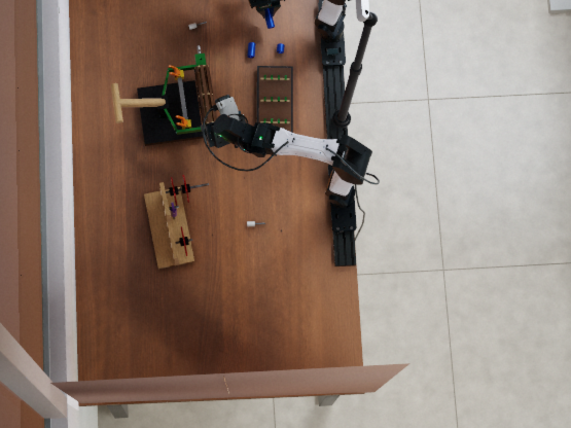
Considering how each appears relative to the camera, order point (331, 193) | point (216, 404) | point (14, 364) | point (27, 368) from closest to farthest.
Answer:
point (14, 364) → point (27, 368) → point (331, 193) → point (216, 404)

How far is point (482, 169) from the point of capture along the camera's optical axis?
16.971 ft

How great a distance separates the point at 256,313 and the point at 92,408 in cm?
74.9

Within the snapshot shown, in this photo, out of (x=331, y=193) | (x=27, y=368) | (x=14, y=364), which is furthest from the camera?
(x=331, y=193)

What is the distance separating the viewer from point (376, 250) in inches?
200.43

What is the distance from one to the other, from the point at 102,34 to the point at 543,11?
1704mm

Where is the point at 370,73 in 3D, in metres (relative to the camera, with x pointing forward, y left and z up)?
(5.230, -0.296, 0.486)

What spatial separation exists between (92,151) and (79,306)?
0.451 m

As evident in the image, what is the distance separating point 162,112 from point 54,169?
18.41 inches

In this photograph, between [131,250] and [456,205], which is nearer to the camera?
[131,250]

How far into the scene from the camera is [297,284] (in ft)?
14.065

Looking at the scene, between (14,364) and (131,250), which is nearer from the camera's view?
(14,364)

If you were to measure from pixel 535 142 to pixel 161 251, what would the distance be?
5.142ft

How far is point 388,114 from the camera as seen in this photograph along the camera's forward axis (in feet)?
17.060

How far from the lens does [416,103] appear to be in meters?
5.214

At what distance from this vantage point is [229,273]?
4285 mm

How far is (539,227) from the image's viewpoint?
202.22 inches

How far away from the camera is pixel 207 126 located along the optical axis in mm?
4096

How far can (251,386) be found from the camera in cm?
384.1

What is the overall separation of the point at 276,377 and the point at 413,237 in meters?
1.604

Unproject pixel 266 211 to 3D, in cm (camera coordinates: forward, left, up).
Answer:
(433.0, 5.3, 0.7)

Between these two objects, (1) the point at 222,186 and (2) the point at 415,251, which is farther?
(2) the point at 415,251

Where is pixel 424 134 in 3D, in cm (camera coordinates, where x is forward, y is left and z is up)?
(519.1, -47.7, 27.4)
